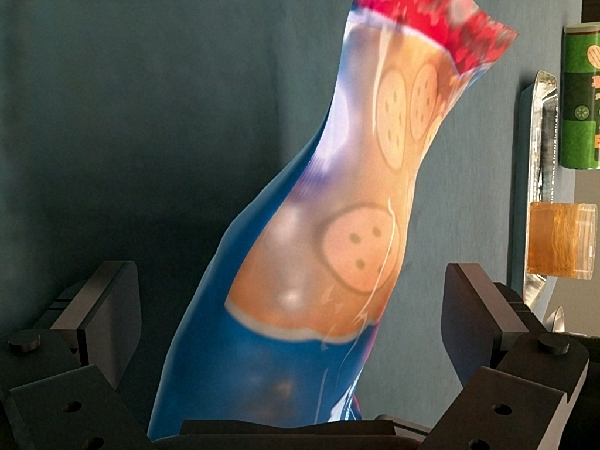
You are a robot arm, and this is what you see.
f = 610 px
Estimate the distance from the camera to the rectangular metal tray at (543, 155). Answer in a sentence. The distance between the lens and the rectangular metal tray at (543, 155) is 74.6 cm.
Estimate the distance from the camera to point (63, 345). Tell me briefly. The distance between the lens and point (63, 345) is 10.6 cm.
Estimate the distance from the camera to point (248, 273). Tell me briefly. The distance between the lens and point (248, 273) is 12.1 cm.
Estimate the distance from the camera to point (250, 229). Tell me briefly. The distance between the lens and point (250, 229) is 12.2 cm.
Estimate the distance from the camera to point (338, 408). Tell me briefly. The distance between the lens and point (338, 408) is 14.8 cm.
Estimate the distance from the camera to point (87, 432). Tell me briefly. The distance between the lens and point (87, 432) is 7.7 cm.
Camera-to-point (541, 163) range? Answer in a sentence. The distance from the camera to point (541, 163) comes out to 74.7 cm.
